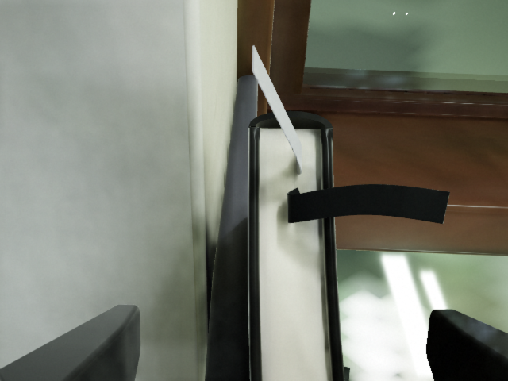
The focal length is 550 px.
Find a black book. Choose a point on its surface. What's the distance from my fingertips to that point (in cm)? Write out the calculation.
Where the fingertips would meet: pixel (285, 333), depth: about 10.9 cm
Black book: pixel (302, 231), depth: about 10.2 cm
Ahead = object depth - fingertip depth = 10.2 - 10.9 = -0.7 cm
Right of the fingertips: about 0.3 cm
Down from the fingertips: about -2.1 cm
Straight-line distance = sqrt(ahead^2 + right^2 + down^2) = sqrt((-0.7)^2 + 0.3^2 + (-2.1)^2) = 2.2 cm
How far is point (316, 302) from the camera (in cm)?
9.8
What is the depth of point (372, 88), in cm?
32.7
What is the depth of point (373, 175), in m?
0.269
